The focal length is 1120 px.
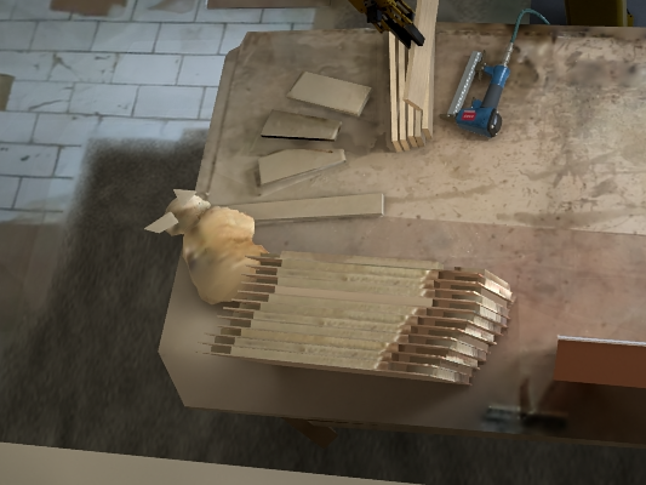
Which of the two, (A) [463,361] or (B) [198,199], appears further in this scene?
(B) [198,199]

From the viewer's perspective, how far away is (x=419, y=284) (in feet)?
6.64

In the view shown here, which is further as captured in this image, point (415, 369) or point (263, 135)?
point (263, 135)

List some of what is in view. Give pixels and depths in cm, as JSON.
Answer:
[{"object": "blue pneumatic nailer", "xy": [472, 117], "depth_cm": 255.5}, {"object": "short beige offcut", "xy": [289, 129], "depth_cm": 271.4}, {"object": "stacked wooden slats", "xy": [438, 297], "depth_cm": 203.8}, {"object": "beige wooden strip", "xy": [412, 74], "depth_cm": 241.6}]

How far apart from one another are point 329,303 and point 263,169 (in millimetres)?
713

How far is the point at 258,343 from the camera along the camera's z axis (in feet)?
6.77

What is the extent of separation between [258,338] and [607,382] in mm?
626

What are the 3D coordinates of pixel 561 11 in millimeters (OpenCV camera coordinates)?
(758, -733, 3576)

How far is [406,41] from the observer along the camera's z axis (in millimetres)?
2439

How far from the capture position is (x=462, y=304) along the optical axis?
81.31 inches

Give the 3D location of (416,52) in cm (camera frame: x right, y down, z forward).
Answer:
(20.2, -41.1, 243.4)

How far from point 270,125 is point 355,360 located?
90.2 cm

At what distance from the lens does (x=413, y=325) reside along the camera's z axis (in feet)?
6.56

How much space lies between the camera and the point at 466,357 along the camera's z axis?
222.4 cm

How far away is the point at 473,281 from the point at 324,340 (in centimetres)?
28.7

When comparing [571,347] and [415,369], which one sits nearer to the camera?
[571,347]

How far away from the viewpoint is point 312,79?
2.75 metres

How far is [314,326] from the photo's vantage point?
2.05 metres
